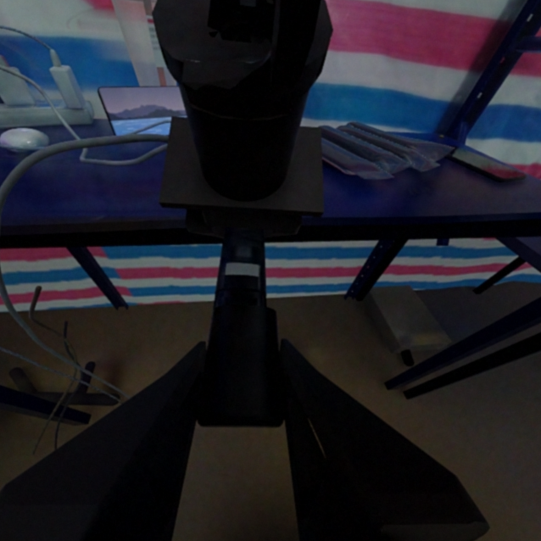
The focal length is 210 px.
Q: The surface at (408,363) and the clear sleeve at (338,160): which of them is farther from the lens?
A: The surface at (408,363) sits farther back.
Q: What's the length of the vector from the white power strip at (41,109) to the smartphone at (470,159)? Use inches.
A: About 33.4 in.
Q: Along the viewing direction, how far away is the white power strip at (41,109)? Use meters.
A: 0.399 m.
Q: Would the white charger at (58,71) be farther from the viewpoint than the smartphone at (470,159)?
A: No
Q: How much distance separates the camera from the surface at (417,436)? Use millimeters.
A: The surface at (417,436) sits about 760 mm away.
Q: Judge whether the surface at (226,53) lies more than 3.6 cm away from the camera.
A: Yes
